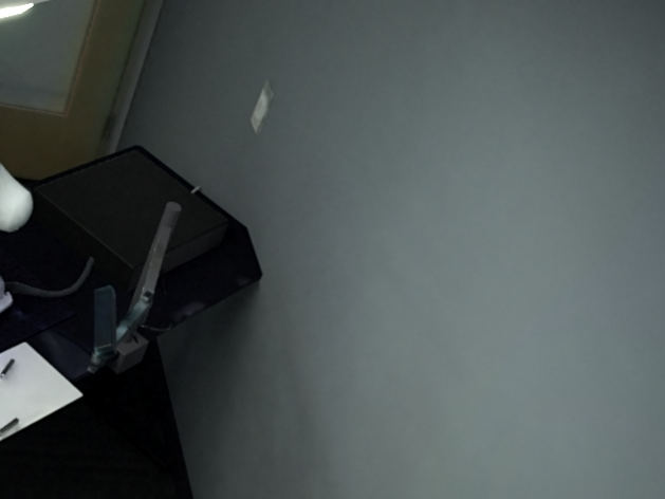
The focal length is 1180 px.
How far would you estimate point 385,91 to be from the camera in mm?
2737

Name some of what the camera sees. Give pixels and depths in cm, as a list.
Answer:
- white board (33,395): 259.1 cm

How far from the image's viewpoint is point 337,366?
2.78m

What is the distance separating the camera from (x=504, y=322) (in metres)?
2.19

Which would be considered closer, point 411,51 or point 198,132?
point 411,51

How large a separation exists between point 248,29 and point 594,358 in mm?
1967

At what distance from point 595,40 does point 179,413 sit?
6.952 feet

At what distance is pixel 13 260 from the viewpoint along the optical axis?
291.3 centimetres

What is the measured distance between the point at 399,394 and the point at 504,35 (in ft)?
2.52

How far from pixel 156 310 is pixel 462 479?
1043mm

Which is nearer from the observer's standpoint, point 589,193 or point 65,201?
point 589,193

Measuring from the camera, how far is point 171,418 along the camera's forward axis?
3.79 m

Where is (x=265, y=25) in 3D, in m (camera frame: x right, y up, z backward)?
(-0.194, 0.649, -3.468)

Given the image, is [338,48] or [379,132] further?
[338,48]

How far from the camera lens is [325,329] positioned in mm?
2866

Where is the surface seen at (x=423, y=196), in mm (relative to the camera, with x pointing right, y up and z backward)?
(192, 112, -2520)

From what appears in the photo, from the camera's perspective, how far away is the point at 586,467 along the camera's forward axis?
193.2 cm

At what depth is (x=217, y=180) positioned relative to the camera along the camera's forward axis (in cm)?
368.4
